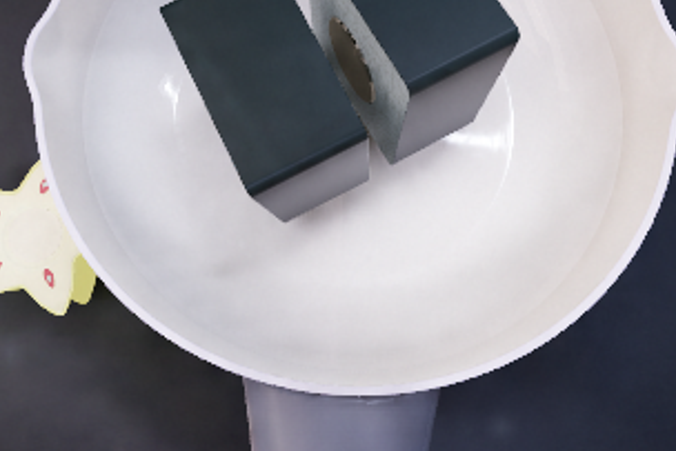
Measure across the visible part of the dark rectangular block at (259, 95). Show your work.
True size ≈ 2.1 cm
Endpoints: (212, 119), (328, 61)
Size in the image = √((328 - 212)² + (119 - 61)²) = 130 px
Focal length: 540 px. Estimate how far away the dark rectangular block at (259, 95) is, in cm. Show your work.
Distance = focal length · true size / size in the image = 540 · 2.1 / 130 = 8.7 cm
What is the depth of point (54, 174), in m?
0.10
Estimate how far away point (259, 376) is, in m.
0.09
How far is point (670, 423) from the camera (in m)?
0.17
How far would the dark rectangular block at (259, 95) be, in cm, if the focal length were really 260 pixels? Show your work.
Distance = focal length · true size / size in the image = 260 · 2.1 / 130 = 4.2 cm
